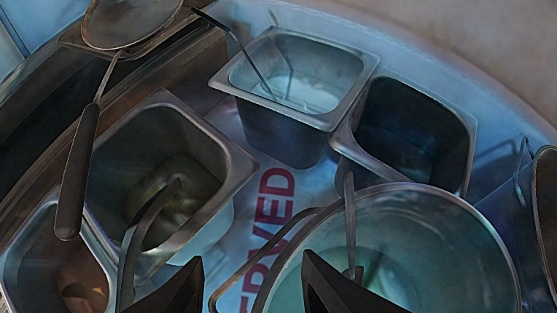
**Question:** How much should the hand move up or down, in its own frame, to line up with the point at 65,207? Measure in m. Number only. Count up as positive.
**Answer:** -0.011

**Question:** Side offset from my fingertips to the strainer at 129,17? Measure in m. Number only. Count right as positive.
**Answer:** -0.200

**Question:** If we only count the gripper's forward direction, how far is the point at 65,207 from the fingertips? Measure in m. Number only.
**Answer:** 0.058

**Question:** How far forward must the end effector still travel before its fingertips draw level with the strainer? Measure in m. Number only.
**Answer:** 0.352

